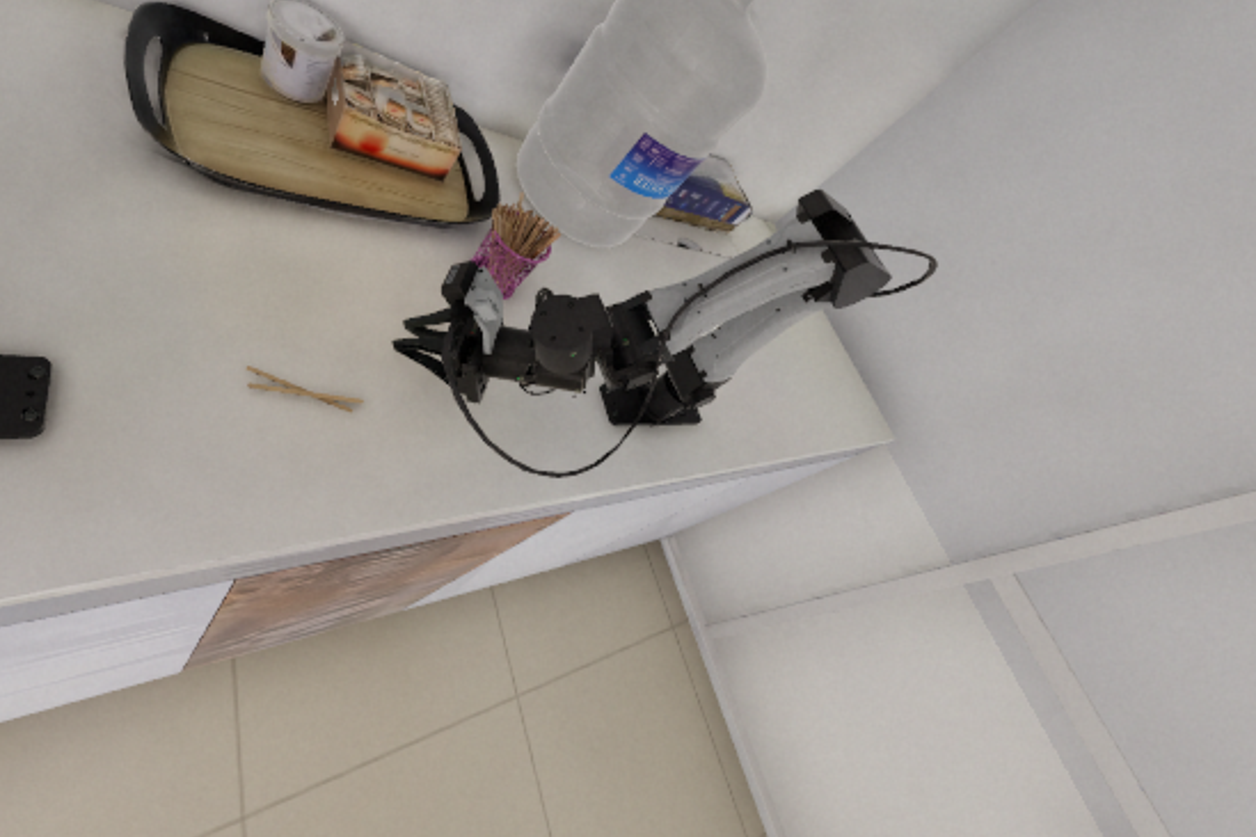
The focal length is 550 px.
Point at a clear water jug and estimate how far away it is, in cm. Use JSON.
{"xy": [660, 58], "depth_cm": 73.9}
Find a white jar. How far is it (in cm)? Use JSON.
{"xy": [296, 74], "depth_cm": 72.9}
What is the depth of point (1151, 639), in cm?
102.7
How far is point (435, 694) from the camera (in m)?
1.288
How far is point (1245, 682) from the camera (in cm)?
94.1
